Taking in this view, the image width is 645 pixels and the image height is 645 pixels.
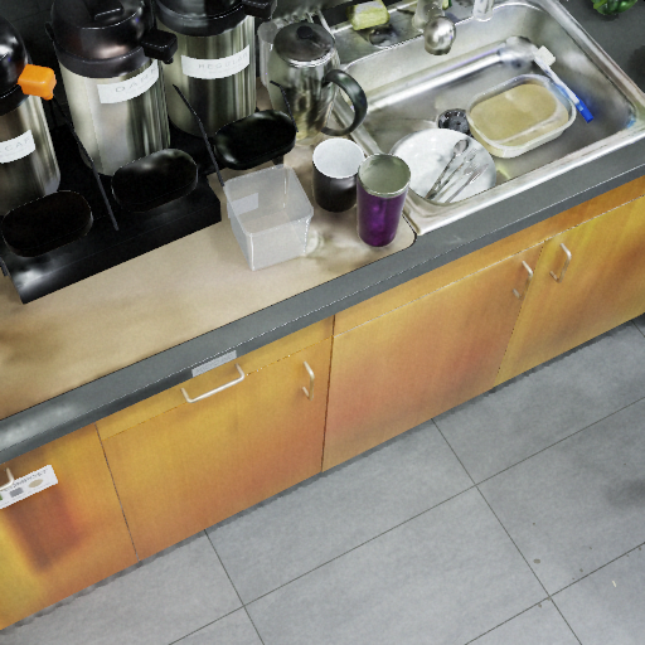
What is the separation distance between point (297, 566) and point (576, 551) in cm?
63.3

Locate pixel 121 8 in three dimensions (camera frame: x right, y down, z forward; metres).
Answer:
(-0.287, -0.449, 1.558)

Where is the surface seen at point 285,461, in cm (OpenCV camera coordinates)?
(-7.8, 29.1, 228.4)

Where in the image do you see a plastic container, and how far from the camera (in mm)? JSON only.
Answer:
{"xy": [515, 101], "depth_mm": 2169}

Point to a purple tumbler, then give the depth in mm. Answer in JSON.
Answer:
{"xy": [374, 208], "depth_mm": 1737}

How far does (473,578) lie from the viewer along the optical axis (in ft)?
7.979

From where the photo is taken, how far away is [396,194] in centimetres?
170.7

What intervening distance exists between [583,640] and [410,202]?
3.598ft

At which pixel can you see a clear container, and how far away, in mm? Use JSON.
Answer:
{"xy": [281, 203], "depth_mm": 1857}

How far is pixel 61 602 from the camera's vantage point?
237.1 cm

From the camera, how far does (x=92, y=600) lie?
2376 mm

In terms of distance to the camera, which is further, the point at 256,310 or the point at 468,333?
the point at 468,333

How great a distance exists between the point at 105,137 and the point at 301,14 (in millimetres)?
580

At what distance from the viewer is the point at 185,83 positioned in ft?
5.789

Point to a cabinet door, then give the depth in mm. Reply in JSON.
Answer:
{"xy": [459, 338], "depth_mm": 2226}

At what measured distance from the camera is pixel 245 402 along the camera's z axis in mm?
1968

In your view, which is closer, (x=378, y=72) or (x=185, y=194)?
(x=185, y=194)

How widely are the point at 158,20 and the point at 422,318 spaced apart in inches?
29.00

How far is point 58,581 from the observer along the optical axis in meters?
2.179

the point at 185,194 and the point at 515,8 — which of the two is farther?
the point at 515,8

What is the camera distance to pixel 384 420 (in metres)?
2.376
